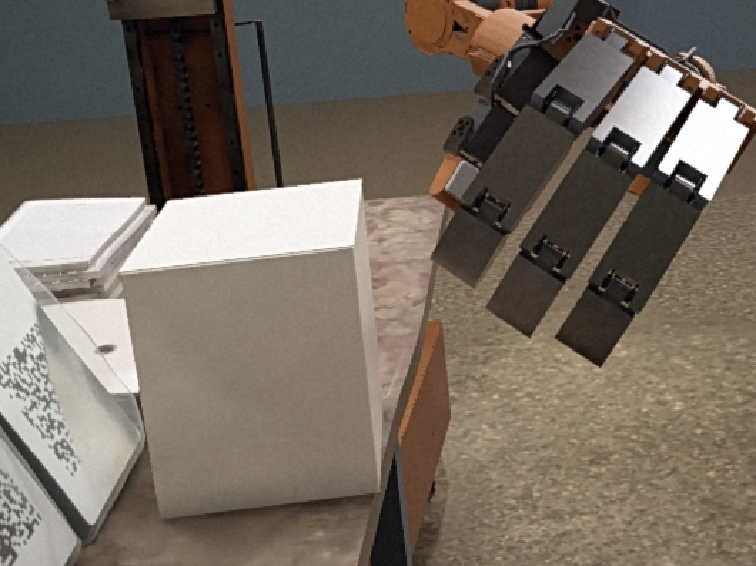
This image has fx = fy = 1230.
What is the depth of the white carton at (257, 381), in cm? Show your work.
True size ≈ 17.7 cm
Edge pixels: (236, 193), (272, 505)
Size in pixels = √((272 - 236)² + (505 - 193)²) = 314 px
Distance from the camera = focal length · true size / size in pixels = 1230 · 17.7 / 314 = 69.3 cm
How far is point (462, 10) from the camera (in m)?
1.16
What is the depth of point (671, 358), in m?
2.33
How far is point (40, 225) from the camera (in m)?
0.98
